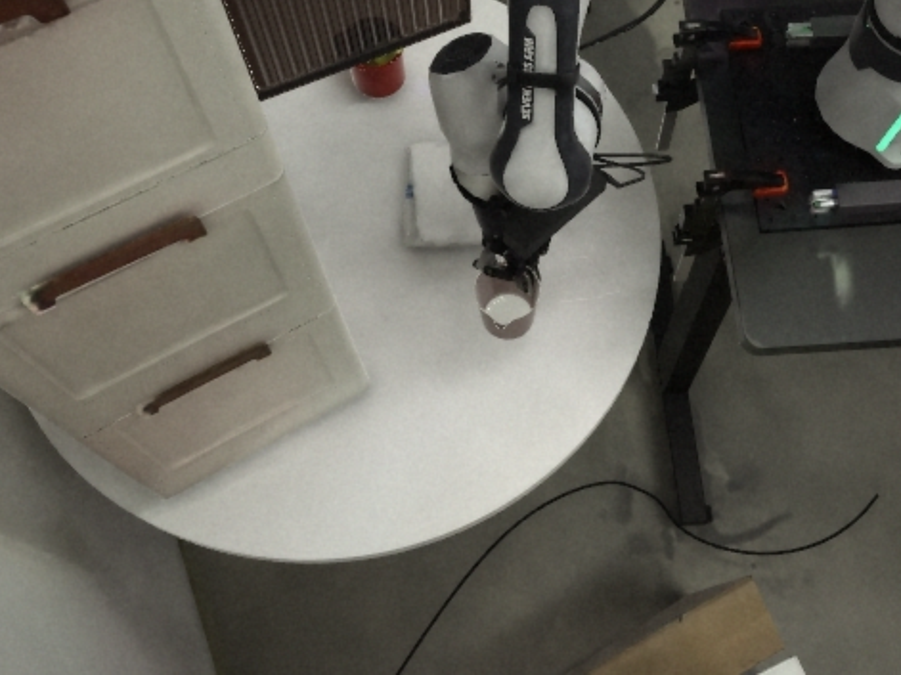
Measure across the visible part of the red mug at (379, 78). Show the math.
Physical size ~ 7.5 cm
Edge pixels: (356, 86), (405, 71)
Apparent size = sqrt((405 - 356)**2 + (86 - 71)**2) = 51 px
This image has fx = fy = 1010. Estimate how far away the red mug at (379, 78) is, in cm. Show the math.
Depth = focal length * physical size / apparent size = 1010 * 7.5 / 51 = 148.5 cm
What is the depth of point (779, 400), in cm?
210.1
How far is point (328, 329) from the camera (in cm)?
110.0
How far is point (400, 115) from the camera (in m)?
1.473
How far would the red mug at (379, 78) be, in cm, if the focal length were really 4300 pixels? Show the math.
Depth = focal length * physical size / apparent size = 4300 * 7.5 / 51 = 632.4 cm
